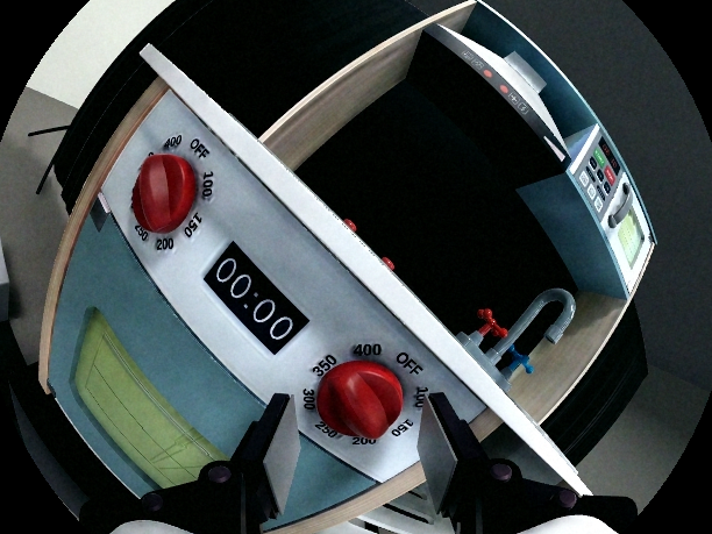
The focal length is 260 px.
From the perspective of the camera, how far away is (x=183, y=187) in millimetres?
93

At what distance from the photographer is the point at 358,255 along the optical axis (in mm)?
87

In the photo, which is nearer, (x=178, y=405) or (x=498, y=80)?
(x=178, y=405)

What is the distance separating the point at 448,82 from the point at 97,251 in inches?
15.91

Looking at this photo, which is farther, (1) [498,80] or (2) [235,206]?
(1) [498,80]

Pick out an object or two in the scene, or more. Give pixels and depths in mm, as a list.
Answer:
- red stove knob (365,401): 95 mm
- red tap handle (488,312): 294 mm
- microwave door (628,242): 242 mm
- oven door (100,353): 118 mm
- faucet (512,334): 306 mm

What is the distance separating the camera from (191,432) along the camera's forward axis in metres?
0.121

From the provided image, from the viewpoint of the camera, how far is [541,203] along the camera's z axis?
1.018 feet

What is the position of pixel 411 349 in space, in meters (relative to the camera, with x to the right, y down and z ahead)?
(0.024, 0.036, 0.107)

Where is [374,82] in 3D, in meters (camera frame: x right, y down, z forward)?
(0.023, -0.241, 0.278)

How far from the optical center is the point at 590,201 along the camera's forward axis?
22.9cm

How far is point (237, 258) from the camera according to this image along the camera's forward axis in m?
0.104

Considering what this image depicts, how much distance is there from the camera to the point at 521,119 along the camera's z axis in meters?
0.224

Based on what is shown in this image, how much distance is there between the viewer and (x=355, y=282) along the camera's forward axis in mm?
105

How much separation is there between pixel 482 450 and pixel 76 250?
0.806 feet

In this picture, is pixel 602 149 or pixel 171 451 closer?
pixel 171 451

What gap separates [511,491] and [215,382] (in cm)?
12.9

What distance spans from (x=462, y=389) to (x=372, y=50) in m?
0.317
